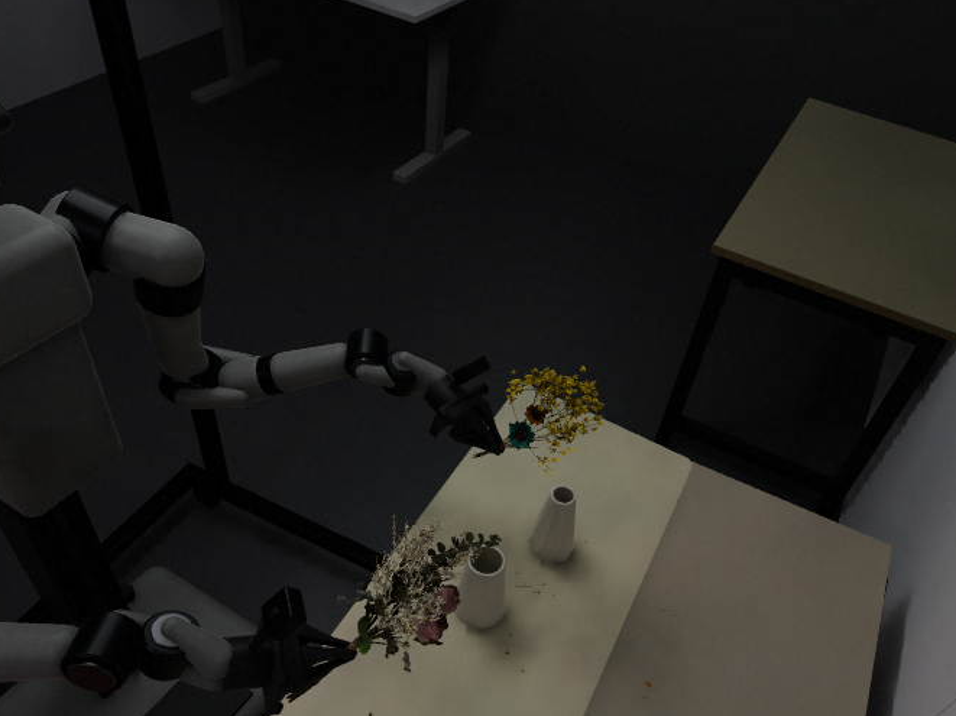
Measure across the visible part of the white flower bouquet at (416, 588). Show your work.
Physical span ≈ 10.6 cm
Endpoints: (376, 565), (455, 611)
Span in the image = √((455 − 376)² + (611 − 565)²) = 91 px
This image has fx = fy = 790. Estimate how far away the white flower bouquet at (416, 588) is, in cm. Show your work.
Distance from the camera = focal length × physical span / span in the image = 790 × 10.6 / 91 = 92.0 cm
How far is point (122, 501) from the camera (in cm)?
225.6
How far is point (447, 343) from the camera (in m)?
2.901
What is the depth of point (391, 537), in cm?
228.1
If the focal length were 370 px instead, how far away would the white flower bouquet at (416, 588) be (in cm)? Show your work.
Distance from the camera = focal length × physical span / span in the image = 370 × 10.6 / 91 = 43.1 cm
